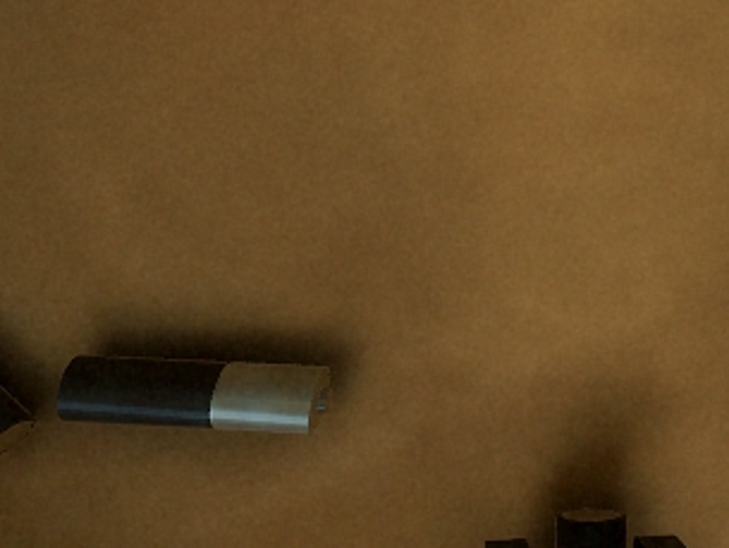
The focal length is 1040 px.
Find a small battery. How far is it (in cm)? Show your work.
Pixel: (127, 398)
Edges: (59, 387), (332, 400)
Apparent size = √((332 − 59)² + (400 − 387)²) = 273 px
Real size ≈ 4.3 cm
Distance from the camera = focal length × real size / apparent size = 1040 × 4.3 / 273 = 16.4 cm
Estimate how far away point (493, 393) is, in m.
0.17
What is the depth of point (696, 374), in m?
0.17
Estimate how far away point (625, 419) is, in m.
0.17
